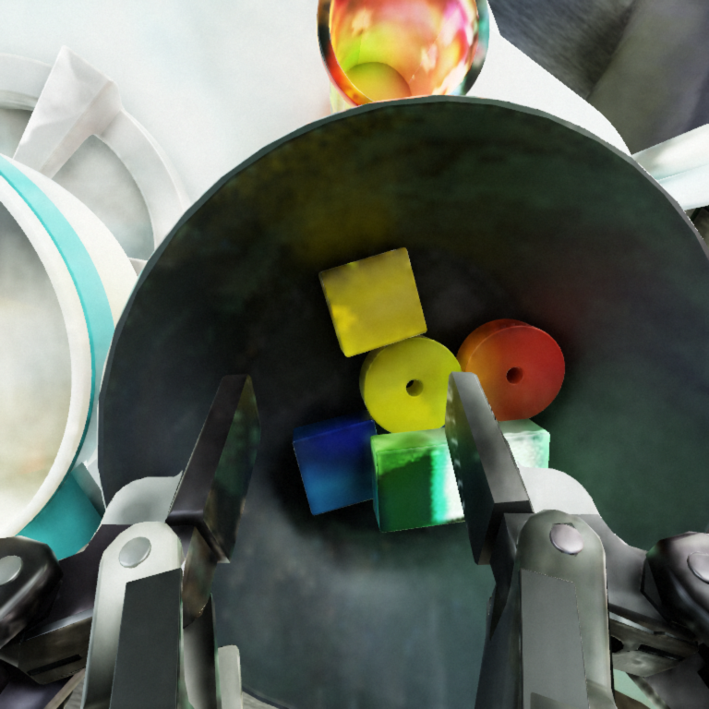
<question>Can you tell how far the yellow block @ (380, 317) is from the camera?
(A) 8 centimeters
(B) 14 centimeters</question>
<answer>B</answer>
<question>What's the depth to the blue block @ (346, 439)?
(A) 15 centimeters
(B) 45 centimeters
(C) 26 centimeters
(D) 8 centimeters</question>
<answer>A</answer>
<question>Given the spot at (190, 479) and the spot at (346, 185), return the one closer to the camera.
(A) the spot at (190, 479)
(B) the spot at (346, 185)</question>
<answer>A</answer>
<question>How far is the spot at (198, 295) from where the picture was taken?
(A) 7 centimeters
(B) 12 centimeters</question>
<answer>B</answer>
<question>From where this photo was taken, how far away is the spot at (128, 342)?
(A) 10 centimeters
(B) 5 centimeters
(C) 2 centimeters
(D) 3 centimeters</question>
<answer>A</answer>
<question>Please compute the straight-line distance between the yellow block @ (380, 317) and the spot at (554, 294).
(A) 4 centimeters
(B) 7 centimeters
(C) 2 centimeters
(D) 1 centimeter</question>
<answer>B</answer>
